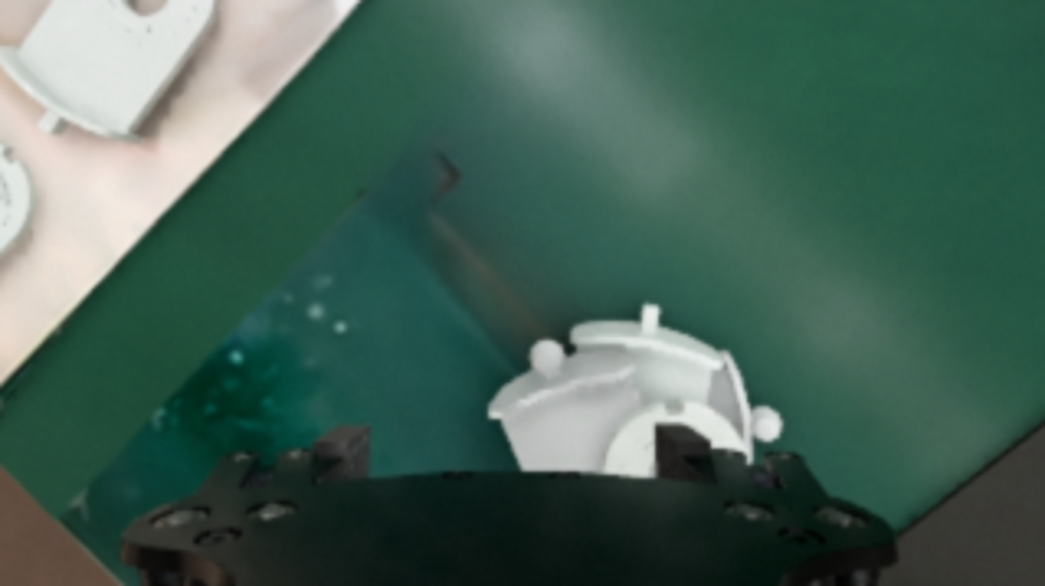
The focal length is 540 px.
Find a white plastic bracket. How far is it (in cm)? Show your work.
Position in the image: (555, 407)
Edge pixels: (488, 403), (635, 410)
Span in the image = √((635 - 488)² + (410 - 403)²) = 147 px
Actual span ≈ 5.6 cm
Distance from the camera = focal length · actual span / span in the image = 540 · 5.6 / 147 = 20.6 cm
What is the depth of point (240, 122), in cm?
22.4
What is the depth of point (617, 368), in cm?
19.7
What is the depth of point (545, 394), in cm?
19.6
